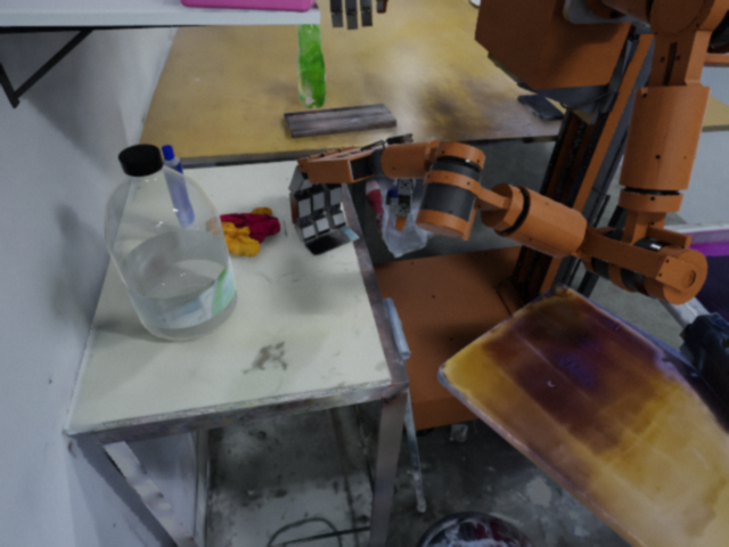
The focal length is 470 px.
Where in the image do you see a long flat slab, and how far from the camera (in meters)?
[349,120], 1.253 meters

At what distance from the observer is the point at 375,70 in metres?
1.57

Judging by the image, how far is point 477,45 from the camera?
1.77 m

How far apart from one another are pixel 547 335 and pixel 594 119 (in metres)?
0.58

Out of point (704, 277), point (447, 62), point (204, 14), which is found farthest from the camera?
point (447, 62)

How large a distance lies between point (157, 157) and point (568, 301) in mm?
668

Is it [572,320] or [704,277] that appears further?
[572,320]

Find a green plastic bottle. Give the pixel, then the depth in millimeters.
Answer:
(316, 95), 1306 millimeters

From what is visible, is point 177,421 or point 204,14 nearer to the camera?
point 204,14

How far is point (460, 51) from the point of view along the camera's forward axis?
1.72 metres

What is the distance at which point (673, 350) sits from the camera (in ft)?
2.38

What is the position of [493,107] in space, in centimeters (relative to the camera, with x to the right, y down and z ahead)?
(37.6, -48.2, 137.2)

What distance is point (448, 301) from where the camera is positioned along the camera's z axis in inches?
62.25

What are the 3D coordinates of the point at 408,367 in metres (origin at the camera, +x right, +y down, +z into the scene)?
(0.128, 0.275, 1.382)

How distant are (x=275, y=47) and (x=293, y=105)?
504 mm

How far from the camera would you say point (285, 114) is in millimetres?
1279

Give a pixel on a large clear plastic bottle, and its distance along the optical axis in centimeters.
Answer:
(147, 220), 59.8 centimeters

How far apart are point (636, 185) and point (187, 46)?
5.355 feet

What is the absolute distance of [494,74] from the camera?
1560 millimetres

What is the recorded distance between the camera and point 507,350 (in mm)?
719
